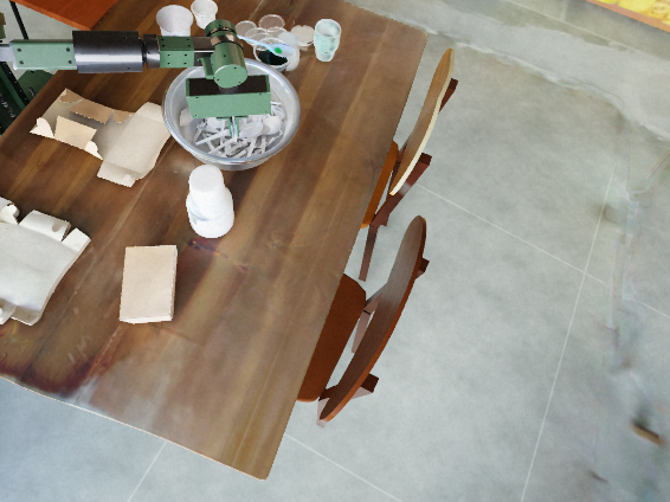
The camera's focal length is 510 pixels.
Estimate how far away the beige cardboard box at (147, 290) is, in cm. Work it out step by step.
Physical span ≈ 15.1 cm
Edges: (146, 321), (150, 246)
Apparent span = √((150 - 146)² + (321 - 246)²) = 75 px
Depth = focal length · physical span / apparent span = 510 · 15.1 / 75 = 102.7 cm
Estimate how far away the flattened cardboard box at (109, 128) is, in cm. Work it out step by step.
Physical span ≈ 28.4 cm
Edges: (59, 96), (156, 158)
Apparent span = √((156 - 59)² + (158 - 96)²) = 115 px
Depth = focal length · physical span / apparent span = 510 · 28.4 / 115 = 125.9 cm
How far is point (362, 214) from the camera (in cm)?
121.9
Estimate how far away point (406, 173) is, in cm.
114.8
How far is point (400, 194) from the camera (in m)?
1.344
